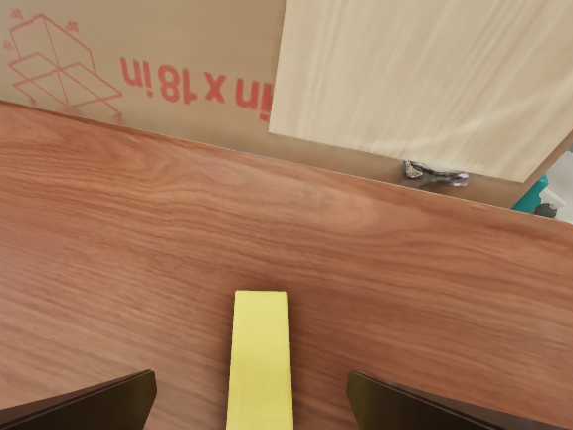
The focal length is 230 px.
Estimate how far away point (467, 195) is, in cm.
20.3
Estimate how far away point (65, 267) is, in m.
0.147
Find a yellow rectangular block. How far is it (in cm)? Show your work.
Location: (251, 379)
Endpoints: (231, 360), (290, 360)
Size in pixels = 290 - 231 = 59 px
Real size ≈ 2.8 cm
Distance = focal length * real size / size in pixels = 230 * 2.8 / 59 = 10.9 cm
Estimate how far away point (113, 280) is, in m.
0.143
